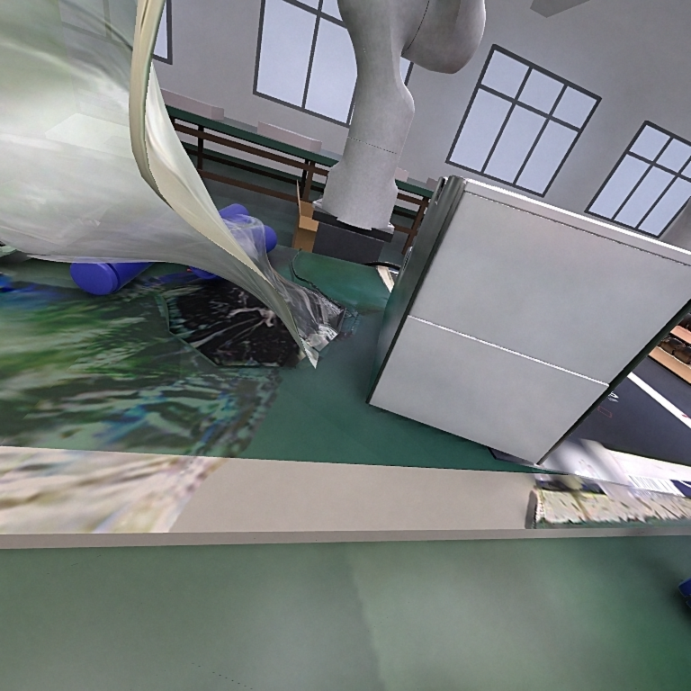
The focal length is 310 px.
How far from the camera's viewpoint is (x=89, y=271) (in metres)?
0.22

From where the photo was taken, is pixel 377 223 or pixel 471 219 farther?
pixel 377 223

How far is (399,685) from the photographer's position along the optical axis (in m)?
0.12

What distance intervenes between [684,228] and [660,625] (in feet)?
2.92

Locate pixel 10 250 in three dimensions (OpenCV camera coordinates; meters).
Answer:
(-0.211, -0.060, 0.195)

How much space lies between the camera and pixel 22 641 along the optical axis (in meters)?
0.10

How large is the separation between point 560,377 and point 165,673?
220 millimetres

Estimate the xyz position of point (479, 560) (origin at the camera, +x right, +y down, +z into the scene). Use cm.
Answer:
(7.1, 11.5, 16.5)

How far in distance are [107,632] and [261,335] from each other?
0.17 metres

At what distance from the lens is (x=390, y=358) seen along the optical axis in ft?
0.64

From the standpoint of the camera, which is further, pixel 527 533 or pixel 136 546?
pixel 527 533

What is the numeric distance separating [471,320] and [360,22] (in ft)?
1.87

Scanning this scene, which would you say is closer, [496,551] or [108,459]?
[108,459]

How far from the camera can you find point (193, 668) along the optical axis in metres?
0.11

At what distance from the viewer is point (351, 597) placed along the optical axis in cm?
13.5

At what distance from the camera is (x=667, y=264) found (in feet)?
0.46

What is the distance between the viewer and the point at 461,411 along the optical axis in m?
0.20
